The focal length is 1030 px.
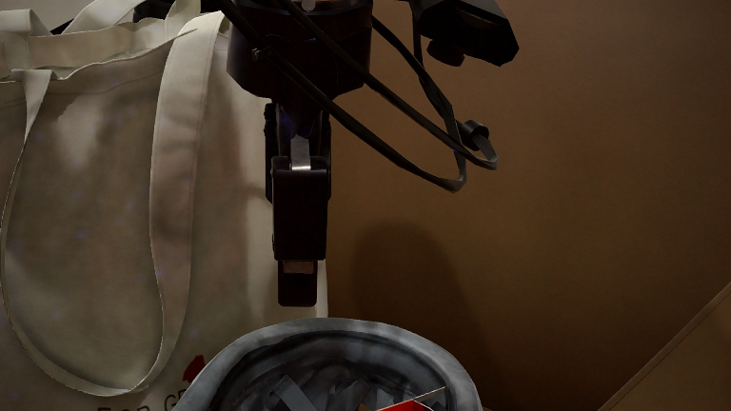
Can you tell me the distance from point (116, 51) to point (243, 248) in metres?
0.233

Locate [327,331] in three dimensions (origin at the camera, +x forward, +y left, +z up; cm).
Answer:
(76.2, 2.8, -9.4)

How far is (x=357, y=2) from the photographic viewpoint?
511 mm

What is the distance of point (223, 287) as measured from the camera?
79.5 cm

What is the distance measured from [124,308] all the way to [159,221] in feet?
0.269

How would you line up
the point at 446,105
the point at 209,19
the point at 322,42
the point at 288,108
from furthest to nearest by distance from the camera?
the point at 209,19 → the point at 446,105 → the point at 288,108 → the point at 322,42

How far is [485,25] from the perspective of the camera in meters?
0.479

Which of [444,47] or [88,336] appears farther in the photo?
[88,336]

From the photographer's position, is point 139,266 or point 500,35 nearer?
point 500,35

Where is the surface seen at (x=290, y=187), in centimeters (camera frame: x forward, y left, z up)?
(50.0, 3.6, 0.9)

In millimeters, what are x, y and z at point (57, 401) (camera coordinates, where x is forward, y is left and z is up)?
(774, 232, -148)

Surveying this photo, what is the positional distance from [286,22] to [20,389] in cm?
42.2

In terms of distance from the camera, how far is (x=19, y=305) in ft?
2.491

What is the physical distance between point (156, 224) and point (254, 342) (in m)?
0.108

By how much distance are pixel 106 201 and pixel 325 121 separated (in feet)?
0.880

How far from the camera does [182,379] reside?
2.586 feet

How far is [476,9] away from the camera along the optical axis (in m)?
0.480

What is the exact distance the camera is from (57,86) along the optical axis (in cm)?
73.0

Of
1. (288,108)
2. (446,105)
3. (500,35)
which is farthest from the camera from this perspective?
(446,105)

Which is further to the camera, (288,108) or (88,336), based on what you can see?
(88,336)

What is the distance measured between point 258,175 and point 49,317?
0.614 ft

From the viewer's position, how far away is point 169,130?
716 mm

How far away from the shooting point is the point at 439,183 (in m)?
0.494
